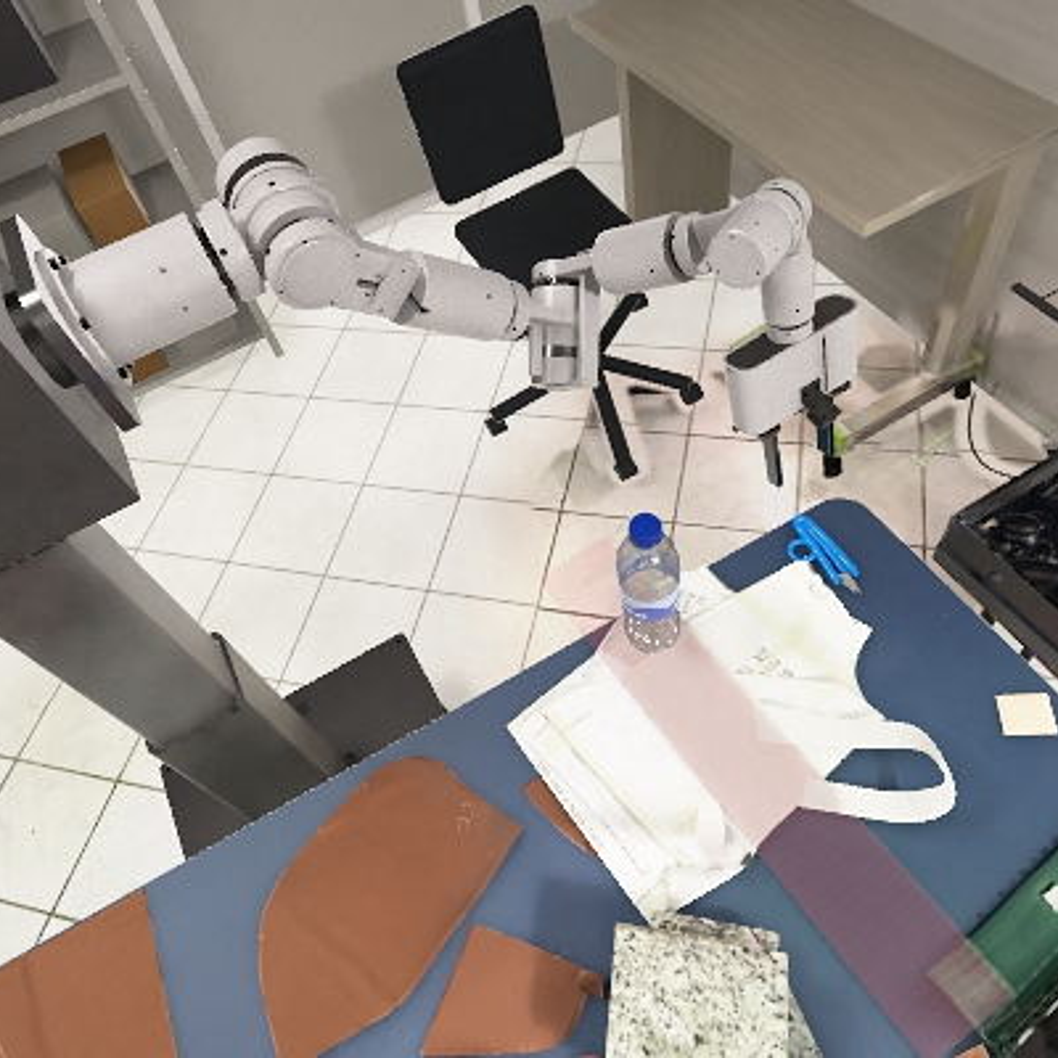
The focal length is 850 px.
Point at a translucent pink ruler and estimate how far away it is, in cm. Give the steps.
Position in the image: (797, 826)
Edge pixels: (735, 822), (806, 761)
Apparent size = sqrt((806 - 735)^2 + (822 - 761)^2) = 94 px
Real size: about 9.6 cm
Depth = focal length * real size / apparent size = 850 * 9.6 / 94 = 86.8 cm
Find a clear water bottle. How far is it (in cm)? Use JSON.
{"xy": [644, 575], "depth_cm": 81.7}
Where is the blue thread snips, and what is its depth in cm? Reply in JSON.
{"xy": [805, 530], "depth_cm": 101.3}
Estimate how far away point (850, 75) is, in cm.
191.3
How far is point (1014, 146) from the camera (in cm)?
168.9
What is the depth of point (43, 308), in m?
0.652
